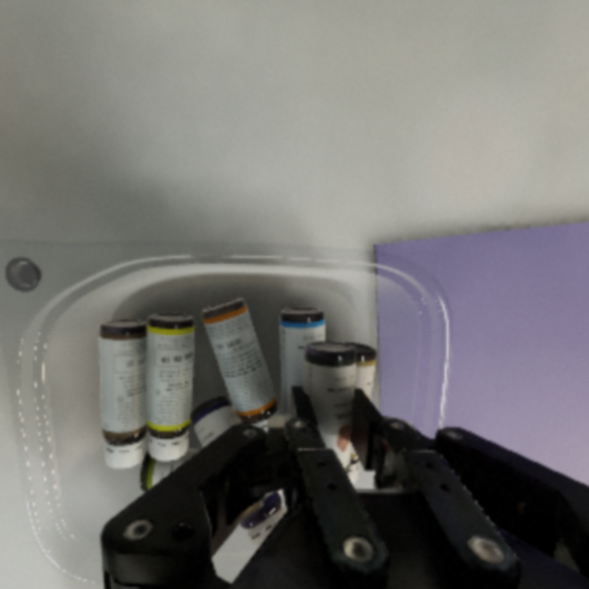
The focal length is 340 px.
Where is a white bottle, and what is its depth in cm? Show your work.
Position in the image: (120, 384)
Edges: (123, 320), (123, 444)
Span in pixels = 444 − 320 = 124 px
Physical span ≈ 6.5 cm
Distance = focal length × physical span / span in pixels = 340 × 6.5 / 124 = 17.8 cm
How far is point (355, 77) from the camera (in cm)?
16.9
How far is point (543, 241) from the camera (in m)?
0.18
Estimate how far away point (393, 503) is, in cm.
8.8
